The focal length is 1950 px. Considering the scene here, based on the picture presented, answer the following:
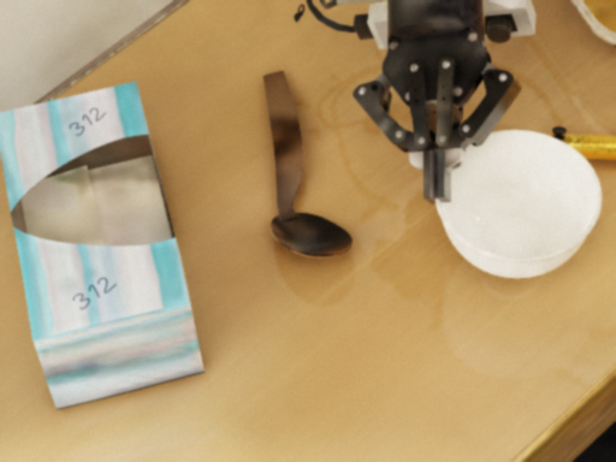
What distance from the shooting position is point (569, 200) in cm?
152.1

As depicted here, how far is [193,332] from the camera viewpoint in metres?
1.460

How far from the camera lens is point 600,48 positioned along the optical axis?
1.668m

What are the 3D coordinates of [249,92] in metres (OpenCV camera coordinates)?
(-0.050, -0.119, 1.672)

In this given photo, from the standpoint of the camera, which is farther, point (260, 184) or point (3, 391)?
point (260, 184)

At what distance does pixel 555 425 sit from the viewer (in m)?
1.458

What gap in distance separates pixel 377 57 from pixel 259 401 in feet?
1.166

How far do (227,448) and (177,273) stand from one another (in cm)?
13.8

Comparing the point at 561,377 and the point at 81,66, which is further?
the point at 81,66

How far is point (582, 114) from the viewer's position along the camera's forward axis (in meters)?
1.626

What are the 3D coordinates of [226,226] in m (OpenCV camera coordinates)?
(-0.066, -0.003, 1.588)

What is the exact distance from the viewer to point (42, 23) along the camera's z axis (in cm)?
167.1

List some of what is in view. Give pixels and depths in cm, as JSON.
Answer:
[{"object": "blue tissue box", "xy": [77, 331], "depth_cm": 142.4}, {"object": "dark spoon", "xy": [288, 149], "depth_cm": 160.7}, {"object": "white bowl", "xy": [544, 179], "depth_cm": 153.3}]

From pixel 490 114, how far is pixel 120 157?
33.5cm

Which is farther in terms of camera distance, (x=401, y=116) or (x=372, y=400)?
(x=401, y=116)

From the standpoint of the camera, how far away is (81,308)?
4.697ft

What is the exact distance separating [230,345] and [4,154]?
23.2 centimetres

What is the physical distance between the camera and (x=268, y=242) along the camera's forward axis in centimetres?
157.5
